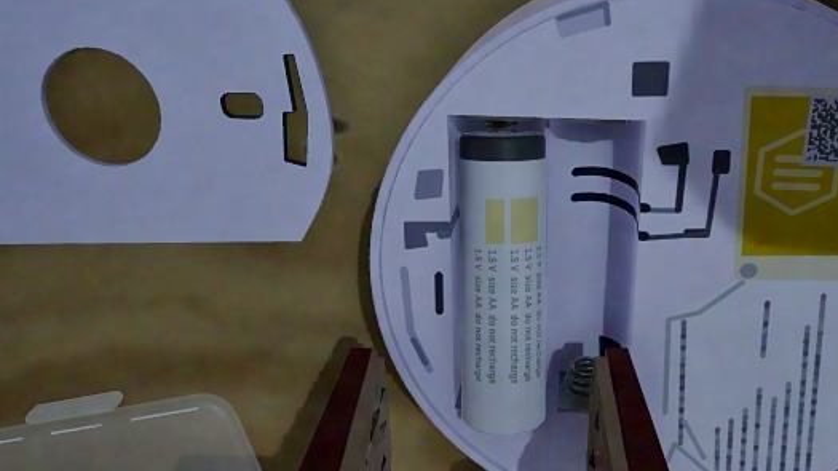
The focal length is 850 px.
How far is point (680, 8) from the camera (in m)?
0.120
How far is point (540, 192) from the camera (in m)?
0.135
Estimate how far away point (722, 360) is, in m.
0.141
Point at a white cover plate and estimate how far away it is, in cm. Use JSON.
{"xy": [187, 59], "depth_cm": 16.9}
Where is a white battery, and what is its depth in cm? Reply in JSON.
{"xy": [511, 217], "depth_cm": 13.2}
